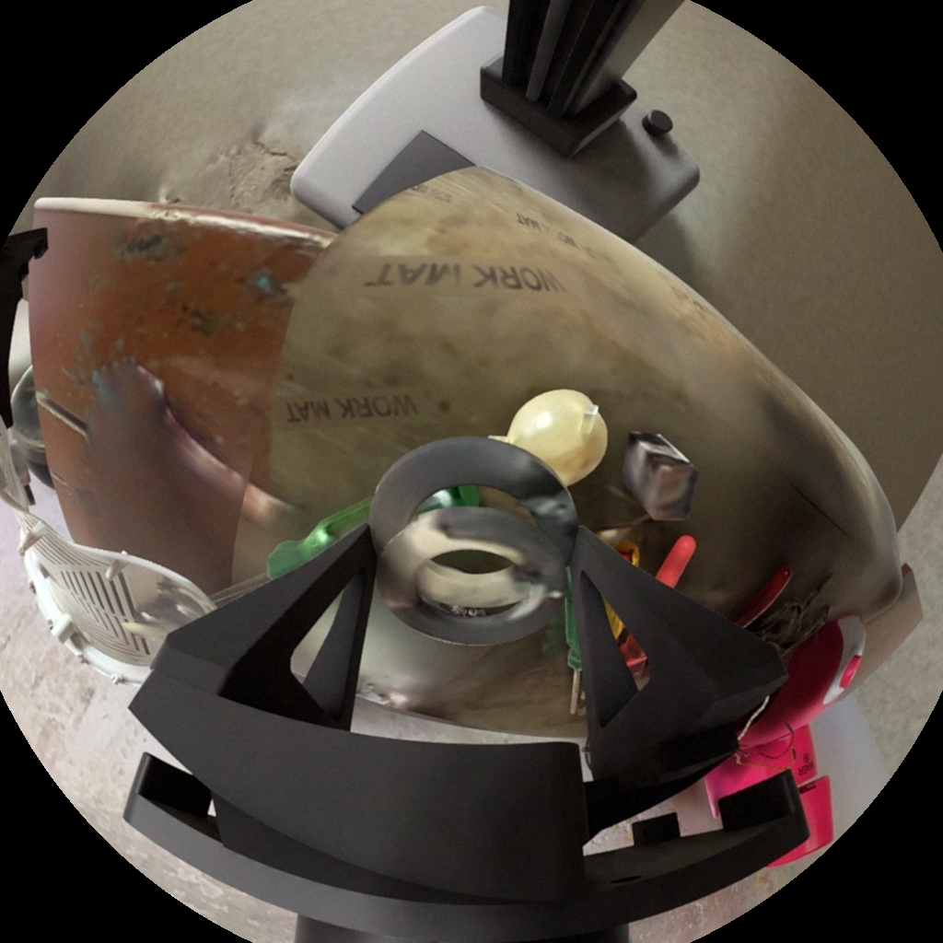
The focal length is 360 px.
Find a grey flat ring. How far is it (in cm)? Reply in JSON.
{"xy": [403, 578], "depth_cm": 11.5}
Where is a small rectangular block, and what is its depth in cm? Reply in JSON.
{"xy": [665, 482], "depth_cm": 12.4}
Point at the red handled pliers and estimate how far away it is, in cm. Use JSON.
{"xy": [769, 598], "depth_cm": 19.8}
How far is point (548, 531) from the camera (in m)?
0.107
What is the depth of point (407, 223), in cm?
12.2
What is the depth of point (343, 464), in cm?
16.9
